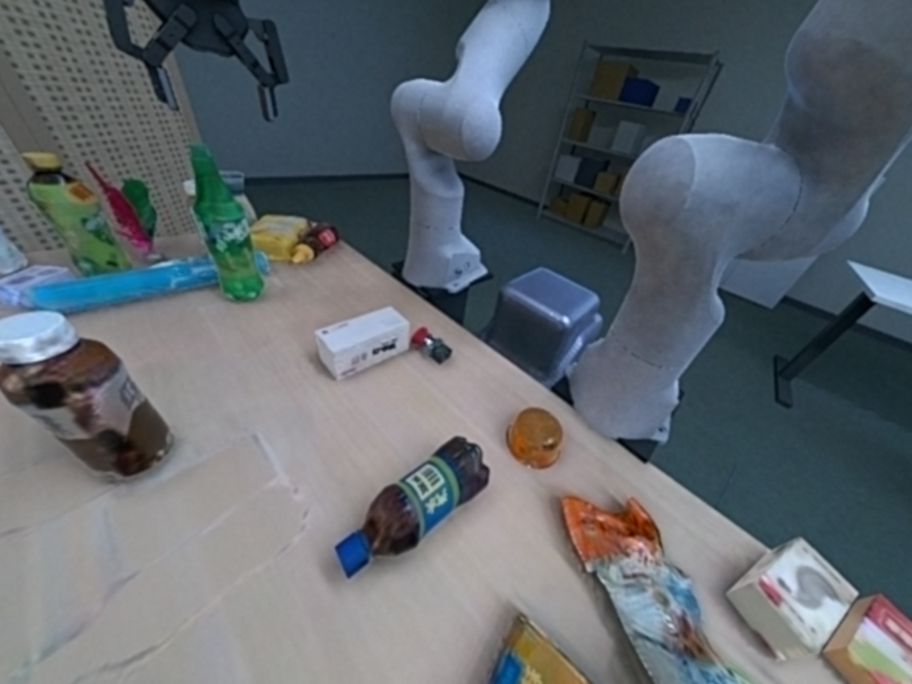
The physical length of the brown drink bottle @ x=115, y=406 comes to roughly 150mm.
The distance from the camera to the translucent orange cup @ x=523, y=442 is 389mm.
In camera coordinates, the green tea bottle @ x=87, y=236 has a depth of 495mm.
